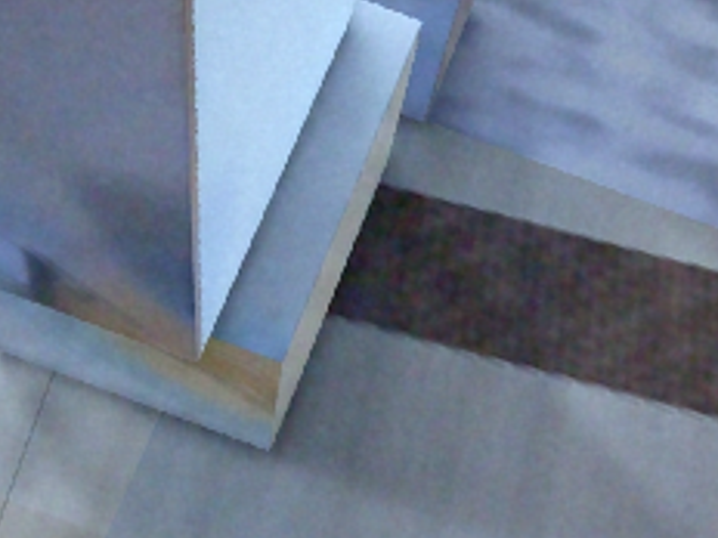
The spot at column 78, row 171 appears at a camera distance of 71cm.
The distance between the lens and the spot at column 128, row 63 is 59cm.
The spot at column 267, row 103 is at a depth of 82cm.
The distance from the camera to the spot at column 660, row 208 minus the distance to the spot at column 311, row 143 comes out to 29cm.
